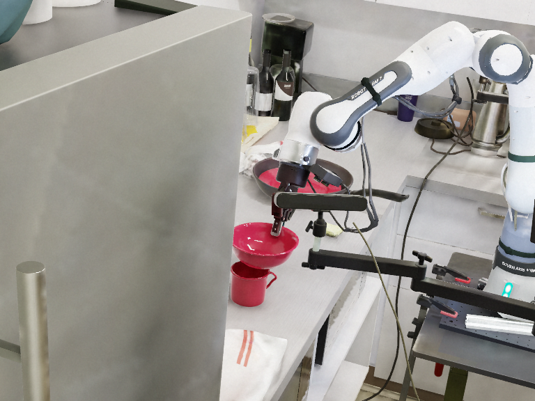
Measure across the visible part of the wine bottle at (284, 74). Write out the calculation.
Physical size ≈ 27.3 cm
Edges: (280, 121), (287, 49)
Size in the image = √((287 − 280)² + (121 − 49)²) = 72 px
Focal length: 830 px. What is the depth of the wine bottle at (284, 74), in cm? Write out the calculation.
Depth = focal length × physical size ÷ size in the image = 830 × 27.3 ÷ 72 = 314.7 cm
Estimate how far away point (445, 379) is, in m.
3.07
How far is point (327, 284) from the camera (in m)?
2.07
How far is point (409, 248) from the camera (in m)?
2.93
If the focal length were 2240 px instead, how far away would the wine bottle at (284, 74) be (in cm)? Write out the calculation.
Depth = focal length × physical size ÷ size in the image = 2240 × 27.3 ÷ 72 = 849.3 cm
